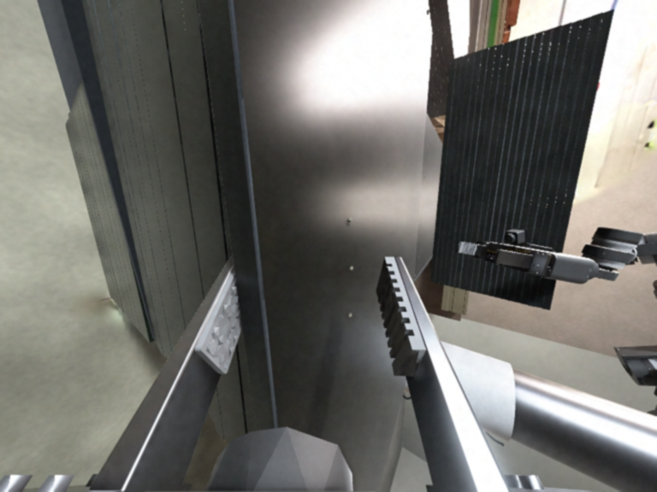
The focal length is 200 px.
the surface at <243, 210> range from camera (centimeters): 7
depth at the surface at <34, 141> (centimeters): 38
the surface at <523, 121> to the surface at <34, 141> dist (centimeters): 109
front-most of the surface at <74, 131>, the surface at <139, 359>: surface at <74, 131>
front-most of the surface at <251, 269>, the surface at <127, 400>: surface at <251, 269>
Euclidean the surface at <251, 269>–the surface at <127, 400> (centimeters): 80
